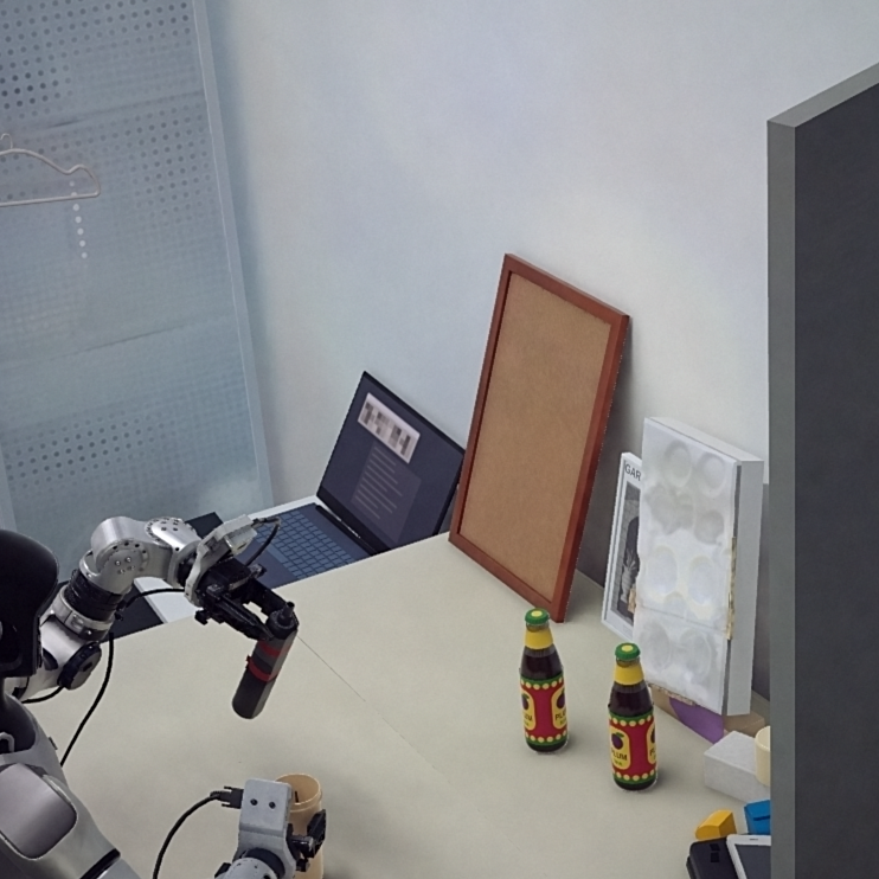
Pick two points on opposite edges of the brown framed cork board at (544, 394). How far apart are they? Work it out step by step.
Real size ≈ 42.1 cm
Opposite edges: (507, 585), (567, 283)
Size in the image = √((567 - 507)² + (585 - 283)²) = 308 px
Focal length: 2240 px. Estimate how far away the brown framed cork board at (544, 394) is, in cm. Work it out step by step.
Depth = focal length × real size / size in the image = 2240 × 42.1 / 308 = 306.2 cm
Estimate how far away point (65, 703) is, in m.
2.839
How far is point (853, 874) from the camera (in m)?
1.740
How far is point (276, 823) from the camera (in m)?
2.296
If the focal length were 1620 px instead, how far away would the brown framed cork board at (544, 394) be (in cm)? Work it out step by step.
Depth = focal length × real size / size in the image = 1620 × 42.1 / 308 = 221.4 cm
